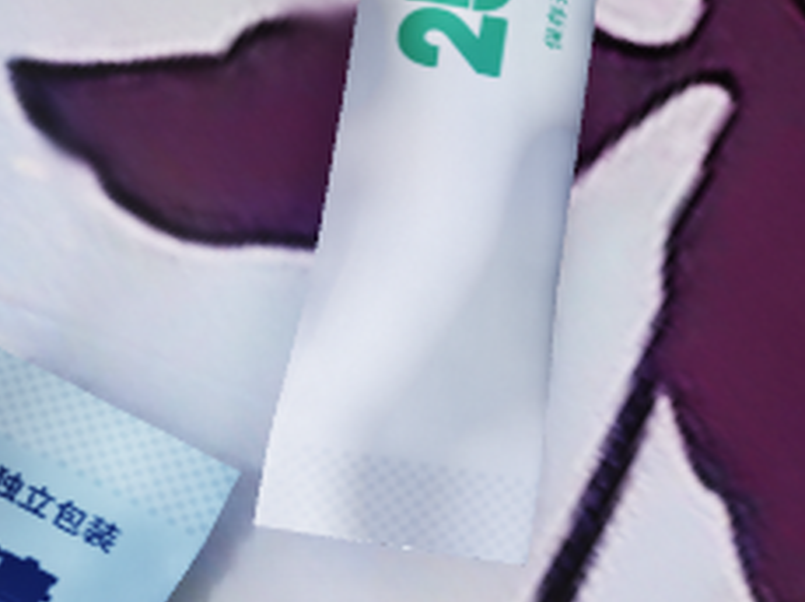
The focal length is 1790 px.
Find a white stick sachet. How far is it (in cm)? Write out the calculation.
Position in the image: (400, 243)
Opposite edges: (357, 11), (591, 46)
Size in the image = sqrt((591 - 357)^2 + (46 - 11)^2) = 237 px
Real size: about 2.1 cm
Distance from the camera = focal length * real size / size in the image = 1790 * 2.1 / 237 = 15.9 cm
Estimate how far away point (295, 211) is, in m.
0.16
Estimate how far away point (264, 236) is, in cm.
15.7
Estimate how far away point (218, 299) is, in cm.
15.6
